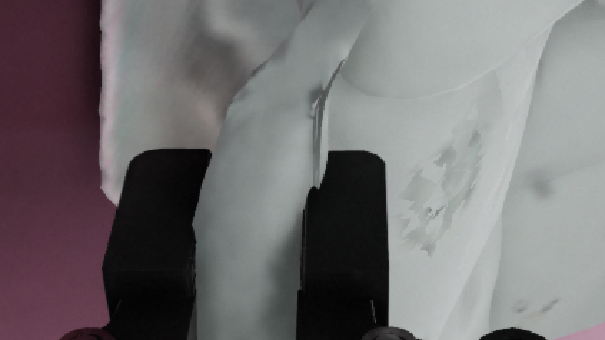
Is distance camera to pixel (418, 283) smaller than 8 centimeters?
No

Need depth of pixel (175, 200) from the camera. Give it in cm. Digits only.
11.8

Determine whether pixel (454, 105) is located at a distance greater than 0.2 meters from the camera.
No

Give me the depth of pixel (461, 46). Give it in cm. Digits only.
12.9

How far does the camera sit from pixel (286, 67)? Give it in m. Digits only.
0.117

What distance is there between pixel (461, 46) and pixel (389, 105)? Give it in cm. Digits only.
1.2

